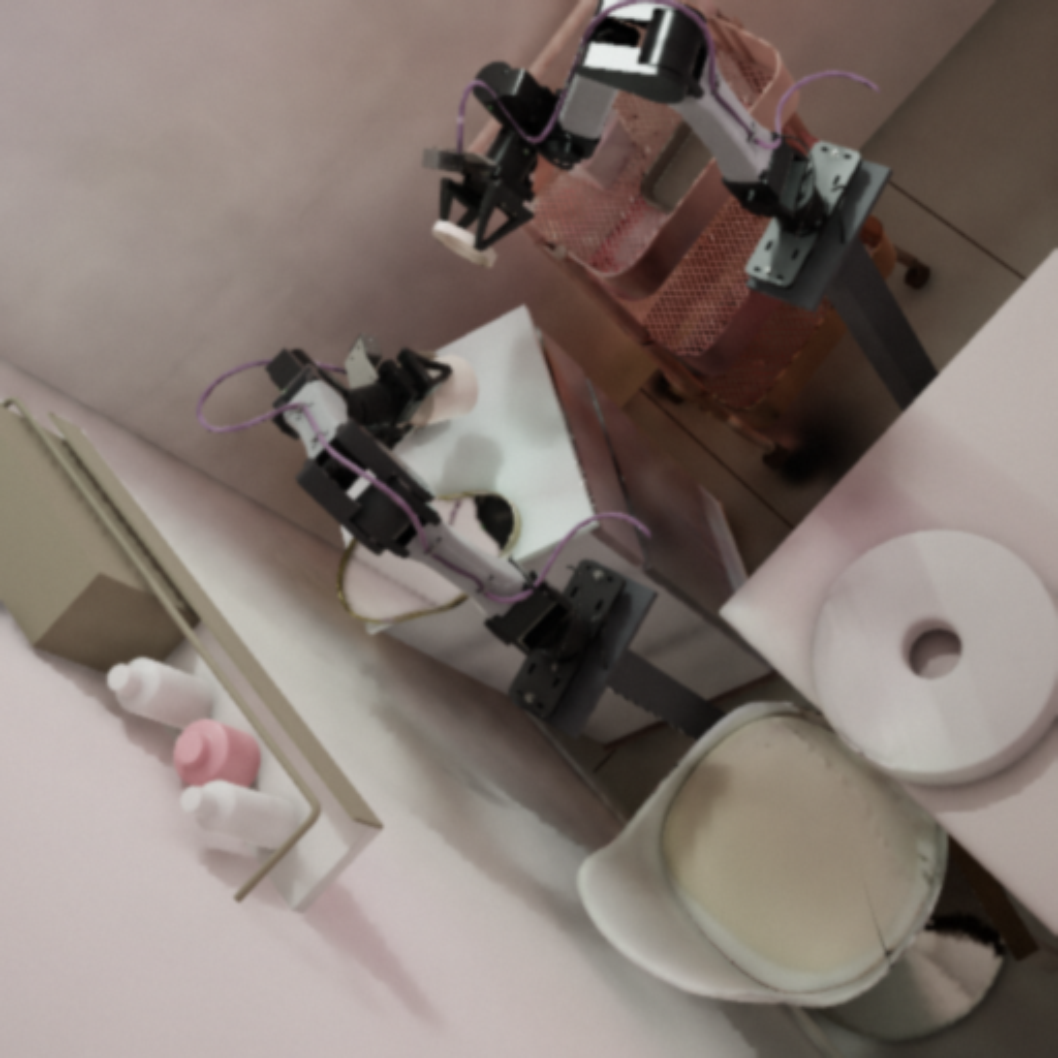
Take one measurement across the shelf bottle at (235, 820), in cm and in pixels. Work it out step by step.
Physical size ≈ 4.3 cm
Edge pixels: (230, 838), (246, 789)
Apparent size = √((246 - 230)² + (838 - 789)²) = 52 px
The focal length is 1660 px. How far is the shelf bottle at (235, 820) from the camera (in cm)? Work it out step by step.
Distance = focal length × physical size / apparent size = 1660 × 4.3 / 52 = 137.3 cm
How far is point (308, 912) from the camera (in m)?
1.471
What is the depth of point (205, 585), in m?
2.082
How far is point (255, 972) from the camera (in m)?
1.290
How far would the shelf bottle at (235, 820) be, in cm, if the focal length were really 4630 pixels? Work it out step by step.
Distance = focal length × physical size / apparent size = 4630 × 4.3 / 52 = 382.9 cm
